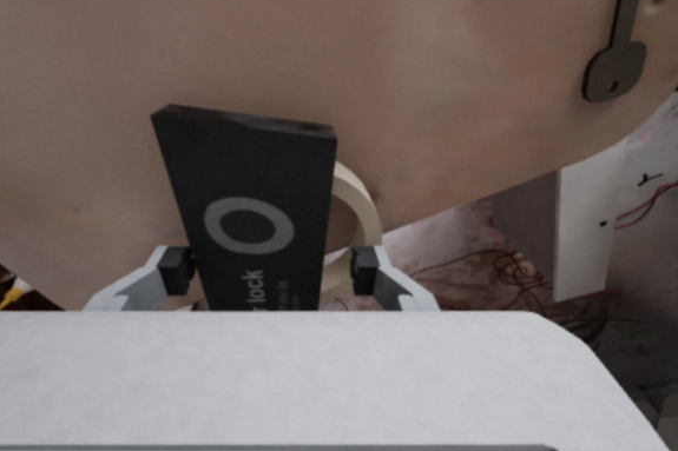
how far is the small key off the gripper centerline, left or right?
1) 0.158 m right
2) 0.158 m left
Answer: 1
Measure the sideways offset of pixel <436, 112> from the jaws.
1) 0.081 m right
2) 0.081 m left
Answer: 1
If you want to line up with pixel <107, 186>, is it a left or a right move?
1) left
2) right
Answer: 1
Which way must you shift to be aligned with pixel <151, 40>: left or right?
1) right
2) left
Answer: 2
How much further along its pointing direction must the tool tip go to reach the level of the small key?
1) 0.035 m
2) 0.055 m
3) 0.087 m
Answer: 1
